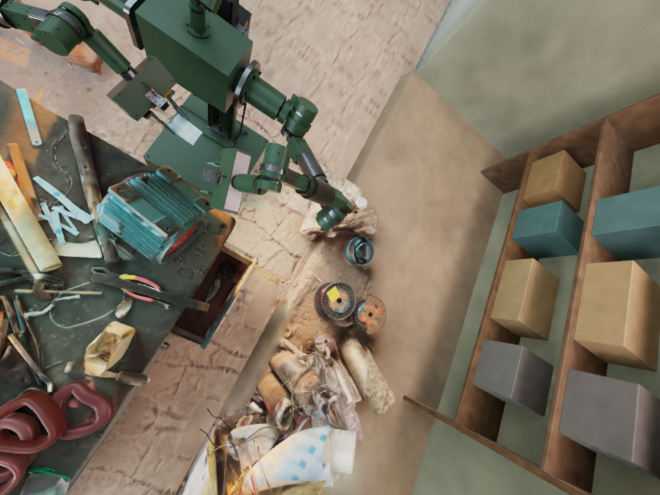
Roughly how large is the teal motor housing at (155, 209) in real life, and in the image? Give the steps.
Physical size: about 27.2 cm
Endpoints: (119, 182), (194, 240)
Apparent size = sqrt((194 - 119)^2 + (240 - 182)^2) = 95 px
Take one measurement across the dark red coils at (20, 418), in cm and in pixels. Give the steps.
Physical size: about 14.3 cm
Endpoints: (10, 400), (39, 451)
Apparent size = sqrt((39 - 10)^2 + (451 - 400)^2) = 59 px
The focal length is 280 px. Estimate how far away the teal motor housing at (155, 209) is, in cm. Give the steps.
Distance = focal length * physical size / apparent size = 280 * 27.2 / 95 = 80.2 cm
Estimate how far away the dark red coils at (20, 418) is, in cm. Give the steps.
Distance = focal length * physical size / apparent size = 280 * 14.3 / 59 = 67.9 cm
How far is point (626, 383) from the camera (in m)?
1.201
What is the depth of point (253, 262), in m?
1.107
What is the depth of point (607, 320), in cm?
137.4
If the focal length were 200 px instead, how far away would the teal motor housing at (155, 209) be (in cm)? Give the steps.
Distance = focal length * physical size / apparent size = 200 * 27.2 / 95 = 57.3 cm
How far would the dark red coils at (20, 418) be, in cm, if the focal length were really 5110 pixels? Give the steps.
Distance = focal length * physical size / apparent size = 5110 * 14.3 / 59 = 1238.5 cm
